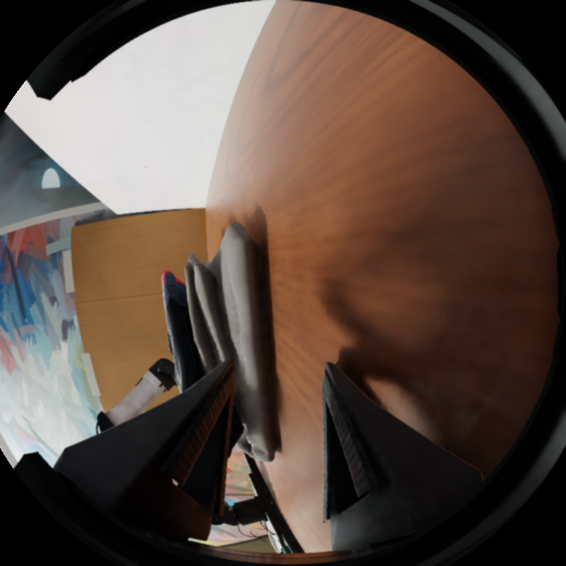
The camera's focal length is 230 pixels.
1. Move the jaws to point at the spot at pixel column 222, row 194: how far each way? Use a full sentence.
For a straight-on approach to the spot at pixel column 222, row 194, shift the end effector 0.112 m left and 0.075 m up.
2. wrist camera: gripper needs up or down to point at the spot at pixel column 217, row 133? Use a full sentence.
In the wrist camera frame, the gripper points at the spot at pixel column 217, row 133 by going up.
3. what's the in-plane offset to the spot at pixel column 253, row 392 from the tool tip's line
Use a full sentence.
Lining the jaws up with the spot at pixel column 253, row 392 requires a translation of 0.025 m left and 0.084 m down.
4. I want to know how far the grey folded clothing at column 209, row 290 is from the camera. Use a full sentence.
The z-distance from the camera to the grey folded clothing at column 209, row 290 is 0.188 m.
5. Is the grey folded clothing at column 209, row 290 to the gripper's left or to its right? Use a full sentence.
To line up with the grey folded clothing at column 209, row 290, the gripper must shift left.
